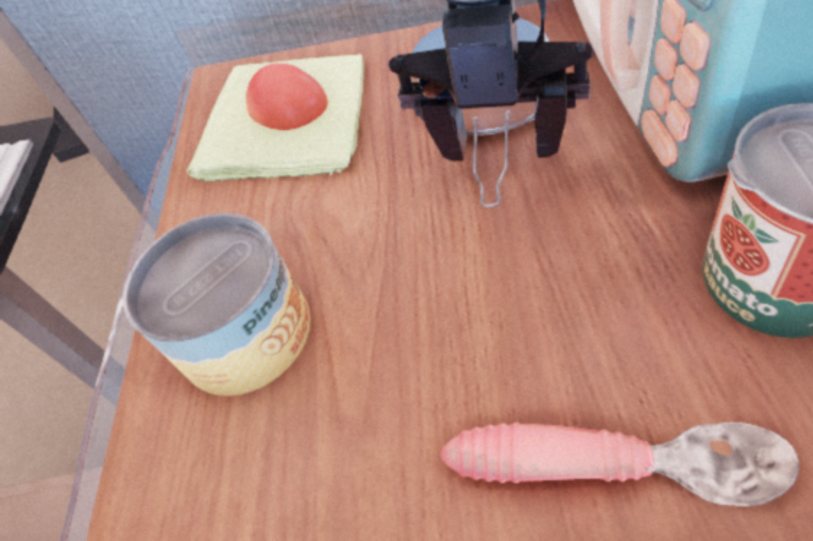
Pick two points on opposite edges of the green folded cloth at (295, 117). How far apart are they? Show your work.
True size: about 10.5 cm
Opposite edges: (207, 122), (359, 114)
Size in pixels = sqrt((359 - 207)^2 + (122 - 114)^2) = 152 px
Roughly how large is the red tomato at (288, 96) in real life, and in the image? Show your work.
True size: about 5.1 cm
Opposite edges: (245, 96), (326, 96)
Size in pixels = 326 - 245 = 81 px
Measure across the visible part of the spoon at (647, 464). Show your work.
True size: about 13.5 cm
Opposite edges: (445, 464), (798, 464)
Size in pixels = 798 - 445 = 353 px
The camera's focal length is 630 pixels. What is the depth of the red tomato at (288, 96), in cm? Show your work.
Distance = focal length * true size / size in pixels = 630 * 5.1 / 81 = 39.7 cm
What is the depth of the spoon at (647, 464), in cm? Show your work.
Distance = focal length * true size / size in pixels = 630 * 13.5 / 353 = 24.1 cm
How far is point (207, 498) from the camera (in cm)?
26.3
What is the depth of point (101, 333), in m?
1.195
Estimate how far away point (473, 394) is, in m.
0.280
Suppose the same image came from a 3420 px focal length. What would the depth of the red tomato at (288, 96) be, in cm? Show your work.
Distance = focal length * true size / size in pixels = 3420 * 5.1 / 81 = 215.3 cm
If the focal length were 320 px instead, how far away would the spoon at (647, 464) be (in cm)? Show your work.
Distance = focal length * true size / size in pixels = 320 * 13.5 / 353 = 12.2 cm
